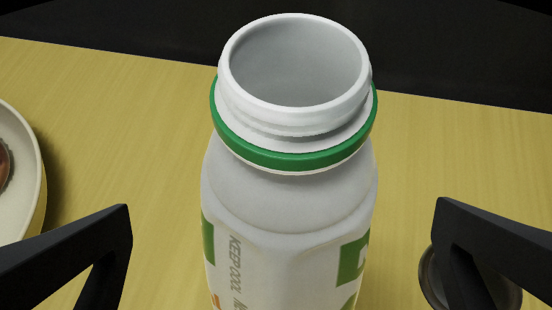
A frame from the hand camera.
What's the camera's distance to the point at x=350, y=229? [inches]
Around 5.1 inches.

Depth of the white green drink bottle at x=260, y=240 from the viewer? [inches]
Around 4.9 inches.

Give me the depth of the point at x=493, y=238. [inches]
Around 3.9 inches.

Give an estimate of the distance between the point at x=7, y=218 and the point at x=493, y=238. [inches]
Around 11.7 inches.

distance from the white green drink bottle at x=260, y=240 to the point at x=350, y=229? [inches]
Around 1.0 inches.

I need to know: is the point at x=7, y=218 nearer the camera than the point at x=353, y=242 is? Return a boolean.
False

